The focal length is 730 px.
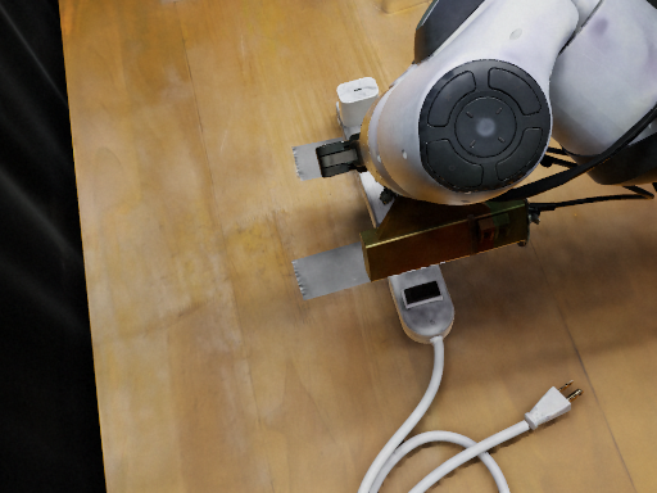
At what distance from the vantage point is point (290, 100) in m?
0.850

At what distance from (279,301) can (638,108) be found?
16.31 inches

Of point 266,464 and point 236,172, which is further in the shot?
point 236,172

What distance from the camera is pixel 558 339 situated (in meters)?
0.693

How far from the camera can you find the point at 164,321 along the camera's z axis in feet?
2.421

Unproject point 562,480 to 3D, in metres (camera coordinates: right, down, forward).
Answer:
(0.204, 0.204, 0.636)

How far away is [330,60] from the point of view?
87.1cm

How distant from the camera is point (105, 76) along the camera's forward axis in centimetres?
89.2

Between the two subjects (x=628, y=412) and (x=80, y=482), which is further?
(x=80, y=482)

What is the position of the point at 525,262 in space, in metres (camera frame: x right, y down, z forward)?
(0.197, 0.016, 0.731)

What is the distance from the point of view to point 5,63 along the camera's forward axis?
2.716 ft

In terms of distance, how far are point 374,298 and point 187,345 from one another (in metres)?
0.191

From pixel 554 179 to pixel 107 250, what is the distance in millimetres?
509

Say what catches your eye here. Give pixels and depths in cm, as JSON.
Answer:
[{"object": "white power strip", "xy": [420, 315], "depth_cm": 68.6}]

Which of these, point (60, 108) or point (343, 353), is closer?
point (343, 353)

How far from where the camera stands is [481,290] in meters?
0.722

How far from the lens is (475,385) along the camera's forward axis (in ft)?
2.232

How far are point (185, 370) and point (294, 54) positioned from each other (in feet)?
1.321
